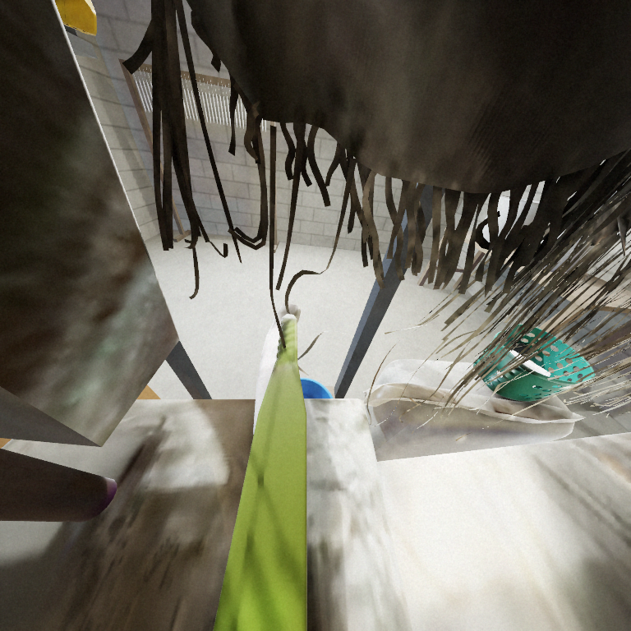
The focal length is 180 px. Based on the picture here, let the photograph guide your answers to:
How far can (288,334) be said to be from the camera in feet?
0.394

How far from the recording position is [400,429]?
0.434m

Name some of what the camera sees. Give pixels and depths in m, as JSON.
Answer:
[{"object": "long green strip", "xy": [272, 574], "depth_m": 0.055}]

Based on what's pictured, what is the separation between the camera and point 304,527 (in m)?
0.063

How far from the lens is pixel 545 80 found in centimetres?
3.1

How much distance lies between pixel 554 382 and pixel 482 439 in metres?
0.187

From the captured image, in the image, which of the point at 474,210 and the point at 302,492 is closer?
the point at 474,210

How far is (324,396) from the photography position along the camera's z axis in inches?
25.30

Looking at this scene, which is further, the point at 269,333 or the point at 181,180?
the point at 269,333

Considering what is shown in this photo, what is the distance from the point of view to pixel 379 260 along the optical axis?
67 mm

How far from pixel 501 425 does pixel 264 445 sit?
0.576 m

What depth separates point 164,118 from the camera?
2.07 inches

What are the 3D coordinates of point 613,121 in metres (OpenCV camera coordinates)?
(0.054, -0.035, 0.033)

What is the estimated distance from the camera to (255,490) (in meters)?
0.067

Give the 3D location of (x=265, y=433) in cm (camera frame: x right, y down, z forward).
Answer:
(-2.2, 5.1, 7.9)

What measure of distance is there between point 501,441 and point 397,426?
0.830 ft

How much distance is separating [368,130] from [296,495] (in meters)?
0.113
